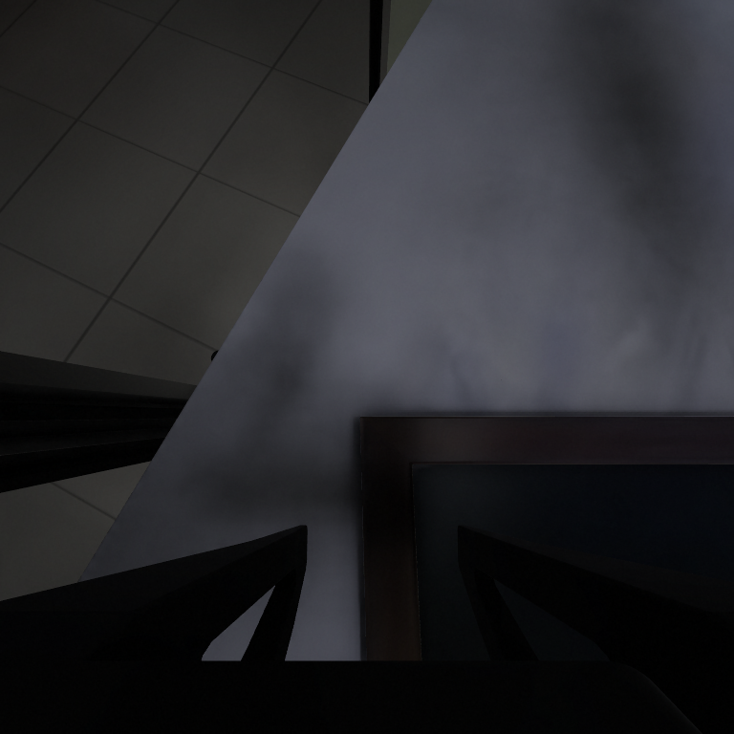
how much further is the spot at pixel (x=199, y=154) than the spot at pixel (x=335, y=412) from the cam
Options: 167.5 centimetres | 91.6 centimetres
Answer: 91.6 centimetres
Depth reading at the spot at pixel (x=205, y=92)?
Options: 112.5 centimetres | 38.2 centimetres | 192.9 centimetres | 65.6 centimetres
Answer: 112.5 centimetres
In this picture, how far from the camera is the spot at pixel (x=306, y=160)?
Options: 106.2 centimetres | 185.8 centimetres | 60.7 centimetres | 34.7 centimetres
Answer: 106.2 centimetres
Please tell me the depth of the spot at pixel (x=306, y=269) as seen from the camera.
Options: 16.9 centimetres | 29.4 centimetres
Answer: 16.9 centimetres
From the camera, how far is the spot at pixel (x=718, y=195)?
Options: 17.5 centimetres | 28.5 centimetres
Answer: 17.5 centimetres
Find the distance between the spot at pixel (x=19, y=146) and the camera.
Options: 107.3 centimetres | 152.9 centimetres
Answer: 107.3 centimetres
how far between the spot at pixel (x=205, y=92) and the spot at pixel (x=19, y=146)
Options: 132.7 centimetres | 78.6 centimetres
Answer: 78.6 centimetres
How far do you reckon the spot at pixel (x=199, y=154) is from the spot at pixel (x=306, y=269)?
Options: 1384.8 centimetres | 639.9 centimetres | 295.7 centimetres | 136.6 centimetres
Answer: 136.6 centimetres
